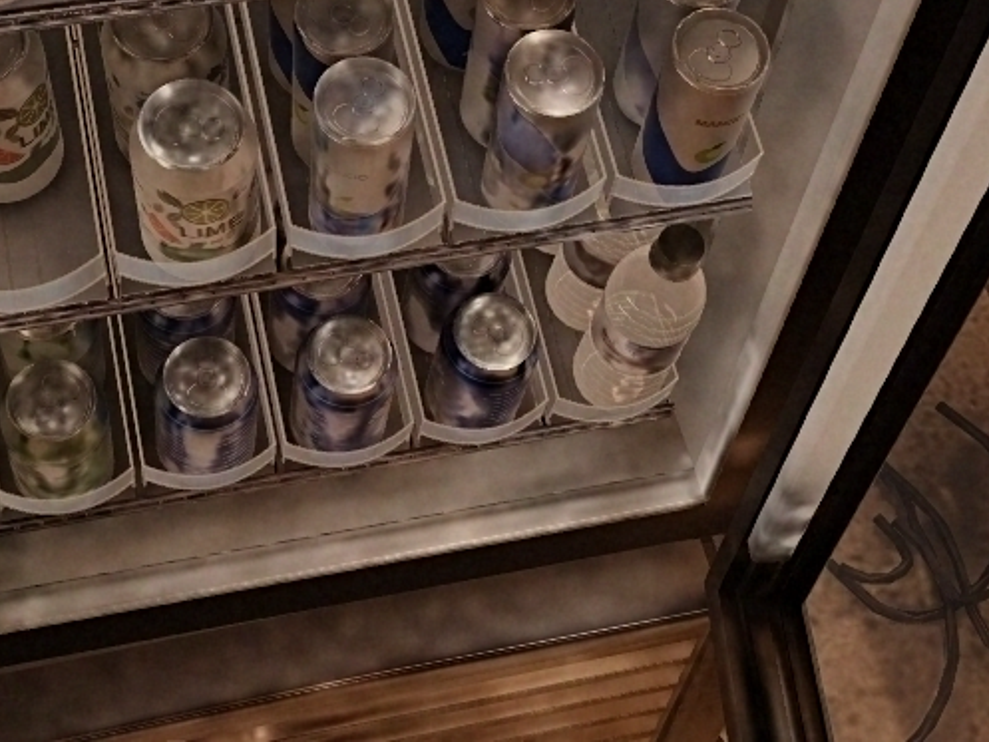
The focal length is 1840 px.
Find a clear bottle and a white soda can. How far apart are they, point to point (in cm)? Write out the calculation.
Clear bottle: at (629, 355), depth ≈ 120.4 cm
White soda can: at (184, 187), depth ≈ 92.5 cm
Difference in the image plane ≈ 26.8 cm
Depth difference = 120.4 − 92.5 = 27.9 cm
Distance = √(difference in the image plane² + depth difference²) = √(26.8² + 27.9²) = 38.7 cm
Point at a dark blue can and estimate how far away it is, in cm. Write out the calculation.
Pixel: (478, 355)
Edges: (436, 348), (531, 375)
Size in the image = √((531 − 436)² + (375 − 348)²) = 99 px
Physical size ≈ 6.4 cm
Distance from the camera = focal length × physical size ÷ size in the image = 1840 × 6.4 ÷ 99 = 118.9 cm
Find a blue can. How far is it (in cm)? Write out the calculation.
Pixel: (188, 432)
Edges: (155, 405), (258, 405)
Size in the image = 258 − 155 = 103 px
Physical size ≈ 6.4 cm
Distance from the camera = focal length × physical size ÷ size in the image = 1840 × 6.4 ÷ 103 = 114.3 cm
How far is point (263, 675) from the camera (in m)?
1.279
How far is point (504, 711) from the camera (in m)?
1.401
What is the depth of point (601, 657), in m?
1.372
